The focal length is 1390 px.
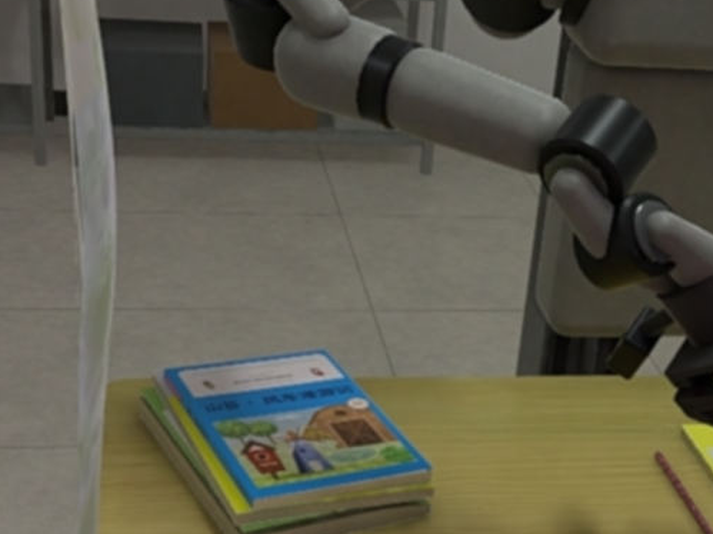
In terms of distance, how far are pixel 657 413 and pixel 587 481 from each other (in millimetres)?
158

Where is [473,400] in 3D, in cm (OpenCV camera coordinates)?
(11.1, 12.6, 130.2)

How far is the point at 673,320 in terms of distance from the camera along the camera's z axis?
3.223 ft

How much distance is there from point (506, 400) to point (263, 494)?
0.34m

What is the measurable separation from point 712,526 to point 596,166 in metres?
0.39

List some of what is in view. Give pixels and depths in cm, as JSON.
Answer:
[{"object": "blue book", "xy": [279, 403], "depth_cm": 118.0}]

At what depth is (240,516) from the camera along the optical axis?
1.04 m

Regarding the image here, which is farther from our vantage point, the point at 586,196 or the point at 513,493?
the point at 513,493

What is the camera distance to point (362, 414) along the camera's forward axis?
46.15 inches

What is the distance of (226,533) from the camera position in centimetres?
107.2

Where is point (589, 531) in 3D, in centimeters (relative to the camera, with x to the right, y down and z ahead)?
(18.9, 21.5, 110.8)

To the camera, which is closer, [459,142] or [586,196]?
[586,196]

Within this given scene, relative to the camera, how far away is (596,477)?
1186 millimetres

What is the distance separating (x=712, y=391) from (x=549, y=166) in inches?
7.64

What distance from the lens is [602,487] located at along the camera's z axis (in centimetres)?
117.2

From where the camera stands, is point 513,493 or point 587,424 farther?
point 587,424

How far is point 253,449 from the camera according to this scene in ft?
3.63

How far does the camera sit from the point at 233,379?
1214mm
